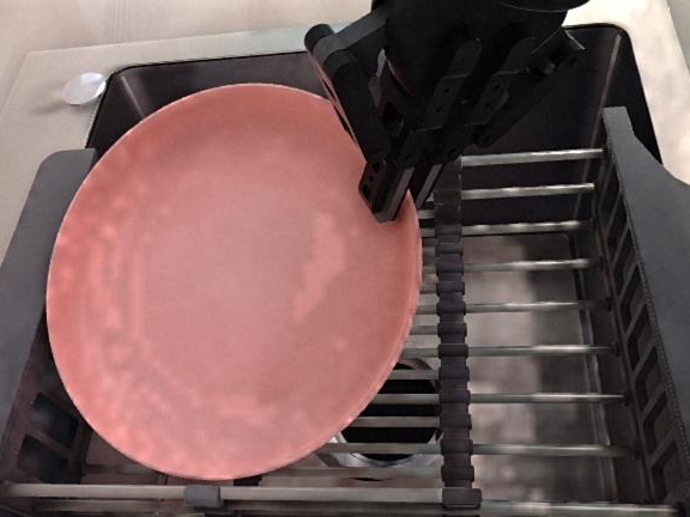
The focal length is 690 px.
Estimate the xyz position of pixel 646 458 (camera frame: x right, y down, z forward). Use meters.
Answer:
(0.147, 0.098, 0.344)

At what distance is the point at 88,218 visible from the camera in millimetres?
373

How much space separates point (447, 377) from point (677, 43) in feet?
0.76

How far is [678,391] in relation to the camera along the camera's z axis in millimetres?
291

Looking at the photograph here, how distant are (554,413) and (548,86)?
278 millimetres

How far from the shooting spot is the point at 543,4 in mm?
225

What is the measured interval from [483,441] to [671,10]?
0.30 metres

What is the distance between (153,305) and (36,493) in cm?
10.7

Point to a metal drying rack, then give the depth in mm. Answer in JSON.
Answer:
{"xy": [682, 266], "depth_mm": 322}

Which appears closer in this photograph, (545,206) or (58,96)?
(58,96)

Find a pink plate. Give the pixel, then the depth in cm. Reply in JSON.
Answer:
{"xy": [256, 352], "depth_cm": 34.5}

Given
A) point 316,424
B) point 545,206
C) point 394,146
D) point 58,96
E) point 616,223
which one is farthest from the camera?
point 545,206

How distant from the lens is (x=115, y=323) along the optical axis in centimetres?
36.7

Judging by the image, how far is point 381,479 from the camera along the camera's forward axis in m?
0.49

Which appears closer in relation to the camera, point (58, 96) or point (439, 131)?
point (439, 131)

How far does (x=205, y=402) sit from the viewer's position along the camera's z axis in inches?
13.55

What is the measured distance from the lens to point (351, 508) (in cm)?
30.5

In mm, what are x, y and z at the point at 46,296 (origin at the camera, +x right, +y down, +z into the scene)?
(-160, 20, 363)

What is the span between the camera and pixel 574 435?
49.0cm
